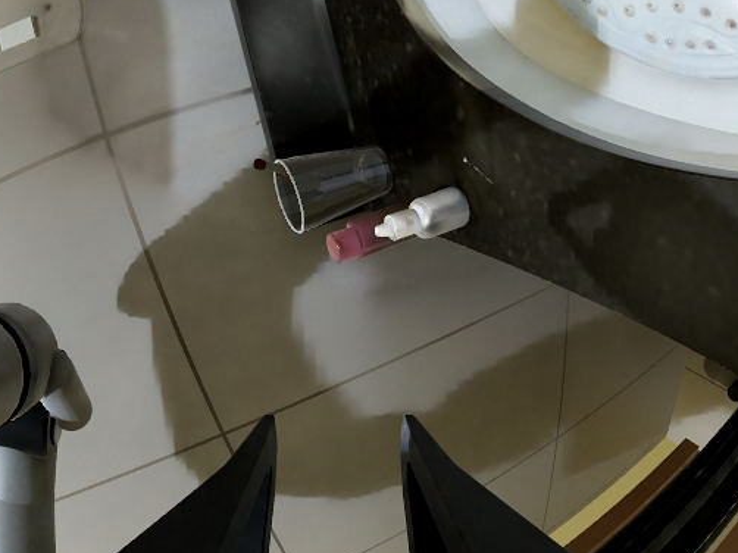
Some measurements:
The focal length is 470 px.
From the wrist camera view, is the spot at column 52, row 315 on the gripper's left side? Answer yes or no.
Yes
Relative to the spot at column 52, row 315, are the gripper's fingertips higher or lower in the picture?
Lower
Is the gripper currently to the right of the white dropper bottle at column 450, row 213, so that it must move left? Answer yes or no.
No
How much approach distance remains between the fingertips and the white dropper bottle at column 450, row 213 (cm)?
Approx. 20.0 cm
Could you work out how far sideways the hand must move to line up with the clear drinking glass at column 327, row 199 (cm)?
Left 0.6 cm
